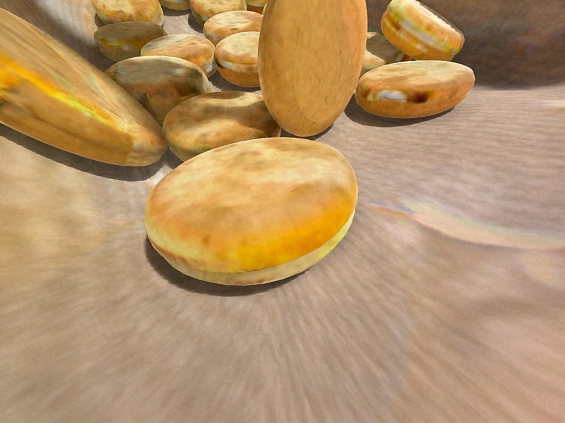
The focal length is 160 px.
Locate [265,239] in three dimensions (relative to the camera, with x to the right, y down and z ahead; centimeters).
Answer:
(-0.5, 0.8, 4.5)

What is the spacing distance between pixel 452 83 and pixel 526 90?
7.6cm

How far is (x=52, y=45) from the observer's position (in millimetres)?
92

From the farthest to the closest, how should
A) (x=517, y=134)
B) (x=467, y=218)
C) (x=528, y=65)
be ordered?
(x=528, y=65) > (x=517, y=134) > (x=467, y=218)

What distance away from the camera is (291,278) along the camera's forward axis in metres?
0.064

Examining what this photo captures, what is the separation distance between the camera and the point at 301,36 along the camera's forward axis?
91 mm

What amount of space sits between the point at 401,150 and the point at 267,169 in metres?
0.104

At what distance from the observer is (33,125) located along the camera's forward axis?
0.070 metres

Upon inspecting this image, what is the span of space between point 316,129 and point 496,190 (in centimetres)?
11.2

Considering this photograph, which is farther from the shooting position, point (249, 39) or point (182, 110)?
point (249, 39)

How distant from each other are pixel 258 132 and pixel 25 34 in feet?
0.387

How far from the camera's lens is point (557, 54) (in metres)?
0.147

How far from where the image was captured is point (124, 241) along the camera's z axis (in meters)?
0.072

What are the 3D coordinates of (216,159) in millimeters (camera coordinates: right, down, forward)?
(-35, -27, 86)

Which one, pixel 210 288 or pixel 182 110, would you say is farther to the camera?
pixel 182 110

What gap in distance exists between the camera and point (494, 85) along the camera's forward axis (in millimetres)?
162

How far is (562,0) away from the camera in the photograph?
0.485 ft
